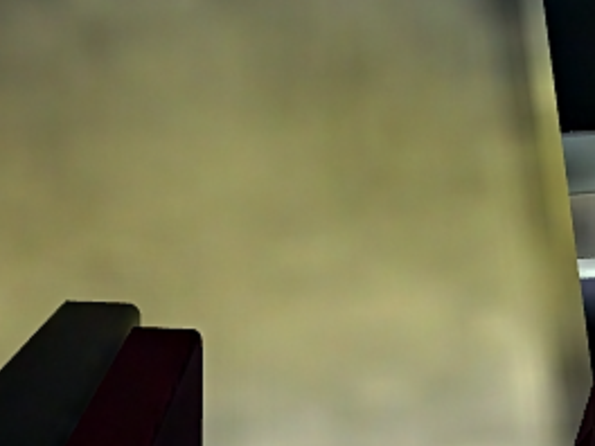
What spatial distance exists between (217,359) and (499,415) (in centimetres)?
1.9

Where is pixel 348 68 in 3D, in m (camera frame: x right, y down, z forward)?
(0.003, -0.010, 0.112)

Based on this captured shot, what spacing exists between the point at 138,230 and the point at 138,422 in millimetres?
51

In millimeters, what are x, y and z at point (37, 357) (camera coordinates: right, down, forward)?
(-10, 5, 70)

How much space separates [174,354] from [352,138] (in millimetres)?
42

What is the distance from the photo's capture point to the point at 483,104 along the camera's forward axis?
111 millimetres

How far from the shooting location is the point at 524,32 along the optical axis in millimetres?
110

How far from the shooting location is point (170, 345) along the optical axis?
0.074 meters

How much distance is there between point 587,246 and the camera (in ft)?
0.419

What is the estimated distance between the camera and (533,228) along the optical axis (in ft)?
0.370

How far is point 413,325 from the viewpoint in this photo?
0.115 metres

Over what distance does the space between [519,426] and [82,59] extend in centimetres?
3.8

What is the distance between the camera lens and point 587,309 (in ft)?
0.475

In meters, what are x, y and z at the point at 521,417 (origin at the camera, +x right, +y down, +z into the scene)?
(0.015, 0.013, 0.116)

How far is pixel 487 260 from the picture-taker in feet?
0.373

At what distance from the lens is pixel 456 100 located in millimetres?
112
